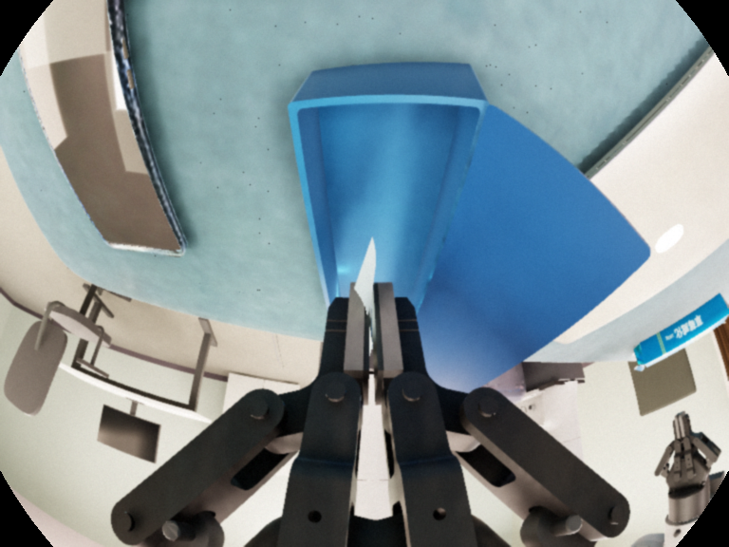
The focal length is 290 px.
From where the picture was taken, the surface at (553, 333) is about 6.9 centimetres away.
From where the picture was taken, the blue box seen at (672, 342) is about 28.6 centimetres away.
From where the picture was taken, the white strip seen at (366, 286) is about 8.1 centimetres away.
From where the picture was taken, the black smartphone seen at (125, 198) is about 11.1 centimetres away.
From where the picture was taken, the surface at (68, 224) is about 13.1 centimetres away.
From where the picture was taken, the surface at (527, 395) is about 55.1 centimetres away.
